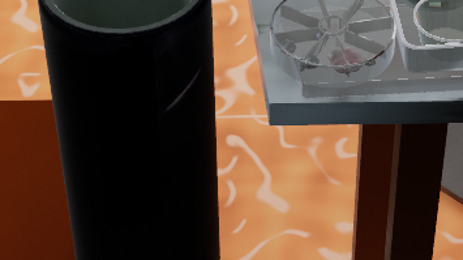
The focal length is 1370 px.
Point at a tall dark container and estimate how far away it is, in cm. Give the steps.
Position in the image: (138, 251)
Edge pixels: (56, 128), (216, 122)
Apparent span = √((216 - 56)² + (128 - 122)²) = 160 px
True span ≈ 13.8 cm
Distance = focal length · true span / apparent span = 1370 · 13.8 / 160 = 118.2 cm
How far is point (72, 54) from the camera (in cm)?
109.9
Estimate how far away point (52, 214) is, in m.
1.408
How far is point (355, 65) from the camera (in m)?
1.066
